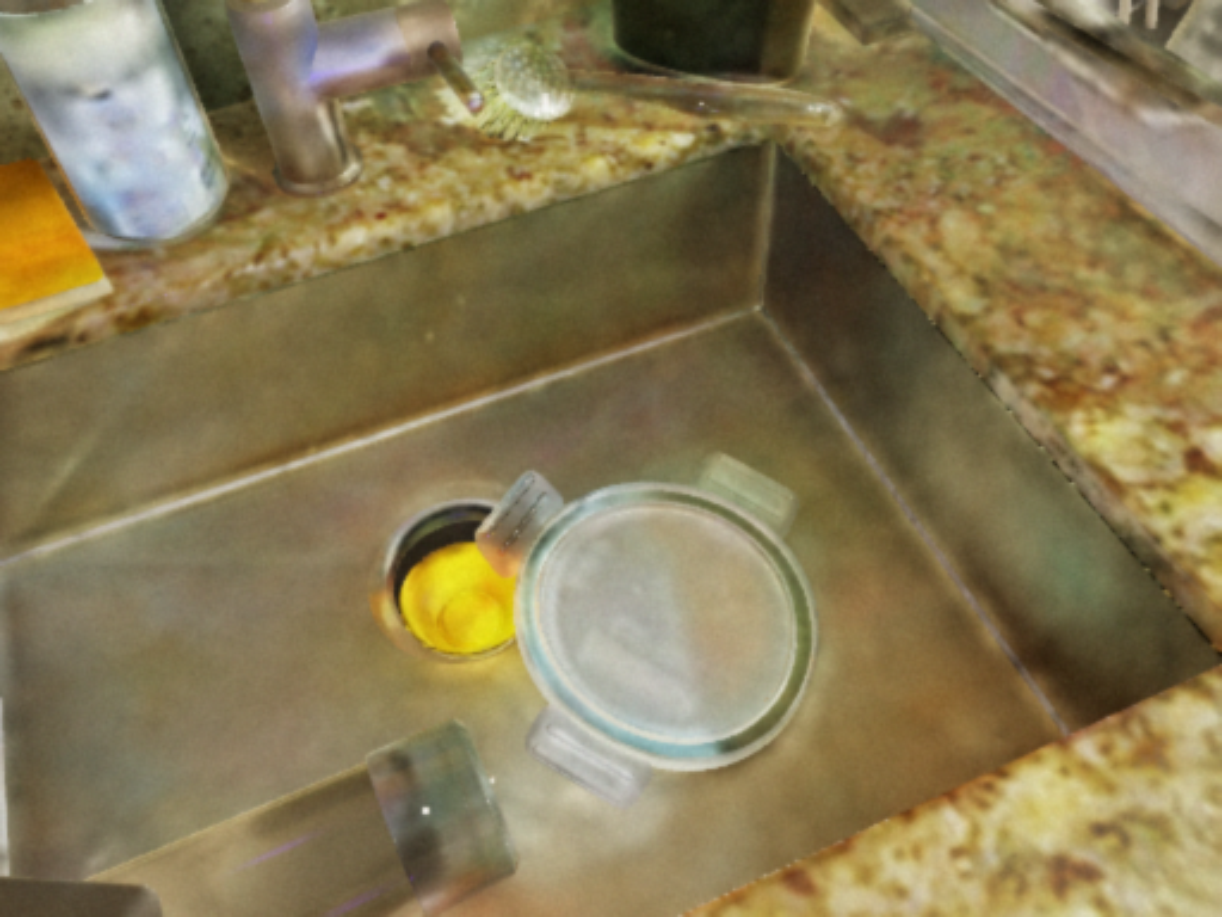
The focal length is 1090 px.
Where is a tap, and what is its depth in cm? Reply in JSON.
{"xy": [306, 87], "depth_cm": 56.0}
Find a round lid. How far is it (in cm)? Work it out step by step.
Position in the image: (688, 624)
Endpoints: (520, 649), (815, 599)
Size in pixels = sqrt((815 - 520)^2 + (649 - 599)^2) = 299 px
Real size: about 16.4 cm
Distance = focal length * real size / size in pixels = 1090 * 16.4 / 299 = 59.8 cm
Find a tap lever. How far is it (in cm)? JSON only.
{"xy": [452, 77], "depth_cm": 54.8}
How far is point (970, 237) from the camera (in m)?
0.560
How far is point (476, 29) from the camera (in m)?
0.694
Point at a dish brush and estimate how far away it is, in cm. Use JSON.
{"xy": [540, 101], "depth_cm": 61.5}
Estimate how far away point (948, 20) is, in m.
0.603
